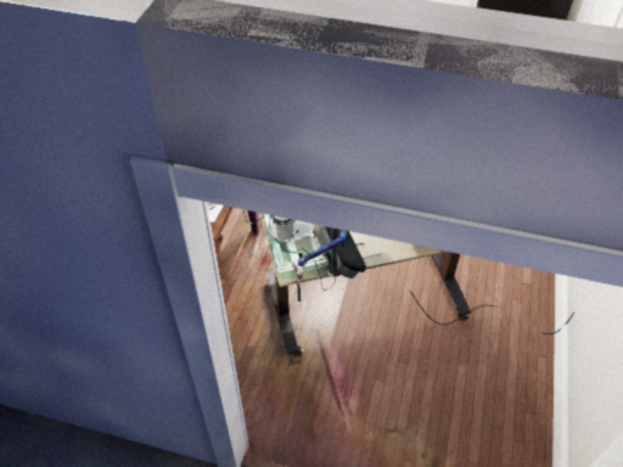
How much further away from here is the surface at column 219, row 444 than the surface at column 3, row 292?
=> Approximately 0.58 m.
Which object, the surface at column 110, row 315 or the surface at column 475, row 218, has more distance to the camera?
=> My answer is the surface at column 110, row 315.
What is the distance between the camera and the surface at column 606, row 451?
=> I'd say 2.38 m.
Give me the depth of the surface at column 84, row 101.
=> I'd say 1.52 m.
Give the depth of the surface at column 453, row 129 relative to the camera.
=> Approximately 1.30 m.
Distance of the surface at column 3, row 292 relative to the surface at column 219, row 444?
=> Just about 1.24 m.
